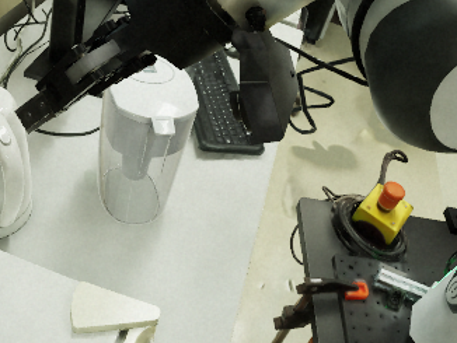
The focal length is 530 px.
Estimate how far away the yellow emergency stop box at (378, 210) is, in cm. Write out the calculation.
True span ≈ 8.0 cm
Edge pixels: (363, 200), (402, 227)
Span in pixels = sqrt((402 - 363)^2 + (227 - 200)^2) = 47 px
Distance from the camera = focal length * true span / span in pixels = 530 * 8.0 / 47 = 90.2 cm
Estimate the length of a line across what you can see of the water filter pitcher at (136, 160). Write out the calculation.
True span ≈ 13.9 cm
Edge pixels: (98, 151), (177, 170)
Span in pixels = sqrt((177 - 98)^2 + (170 - 151)^2) = 81 px
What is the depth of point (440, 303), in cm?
67.2
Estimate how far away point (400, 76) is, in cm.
26.1
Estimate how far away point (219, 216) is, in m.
1.000
